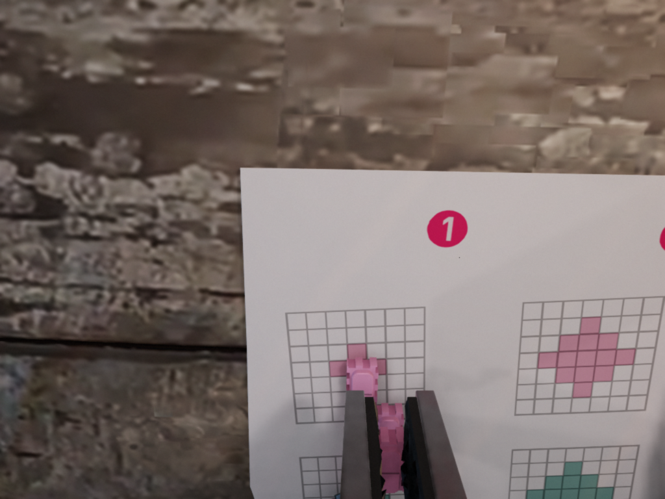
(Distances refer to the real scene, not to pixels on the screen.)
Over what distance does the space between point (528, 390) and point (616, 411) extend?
25 mm

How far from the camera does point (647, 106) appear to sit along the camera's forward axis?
148mm

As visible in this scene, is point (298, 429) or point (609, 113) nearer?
point (609, 113)

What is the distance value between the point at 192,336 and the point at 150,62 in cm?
6.8

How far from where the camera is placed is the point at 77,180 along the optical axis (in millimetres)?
156

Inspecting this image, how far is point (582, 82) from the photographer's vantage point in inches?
5.73

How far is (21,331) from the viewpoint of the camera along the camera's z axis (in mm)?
173

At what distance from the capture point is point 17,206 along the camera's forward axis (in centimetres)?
15.9

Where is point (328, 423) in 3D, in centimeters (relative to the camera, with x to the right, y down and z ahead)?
(-0.1, 4.7, 18.2)

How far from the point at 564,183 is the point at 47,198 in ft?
0.389

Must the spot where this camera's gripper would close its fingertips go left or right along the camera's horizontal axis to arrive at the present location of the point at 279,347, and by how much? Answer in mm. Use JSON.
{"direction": "left", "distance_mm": 26}

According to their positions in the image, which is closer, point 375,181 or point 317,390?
point 375,181

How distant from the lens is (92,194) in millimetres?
157

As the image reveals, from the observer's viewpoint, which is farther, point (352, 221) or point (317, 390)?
point (317, 390)

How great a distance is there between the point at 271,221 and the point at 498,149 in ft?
0.177

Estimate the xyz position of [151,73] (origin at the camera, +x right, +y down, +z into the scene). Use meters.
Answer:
(-0.039, -0.038, 0.145)

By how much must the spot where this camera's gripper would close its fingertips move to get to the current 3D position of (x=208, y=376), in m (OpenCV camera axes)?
(-0.045, -0.009, 0.023)

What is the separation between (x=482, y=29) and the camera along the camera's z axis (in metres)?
0.141

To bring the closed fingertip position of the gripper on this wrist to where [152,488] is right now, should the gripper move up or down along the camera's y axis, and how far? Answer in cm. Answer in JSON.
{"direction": "down", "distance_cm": 2.6}

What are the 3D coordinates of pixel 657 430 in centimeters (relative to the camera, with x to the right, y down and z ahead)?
(8.7, 4.9, 18.2)

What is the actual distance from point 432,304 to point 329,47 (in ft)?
0.215

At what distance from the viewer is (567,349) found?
17.2cm

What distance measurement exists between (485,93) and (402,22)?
0.024 m

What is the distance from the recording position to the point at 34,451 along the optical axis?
0.189 meters

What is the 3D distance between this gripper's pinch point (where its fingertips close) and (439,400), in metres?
0.028
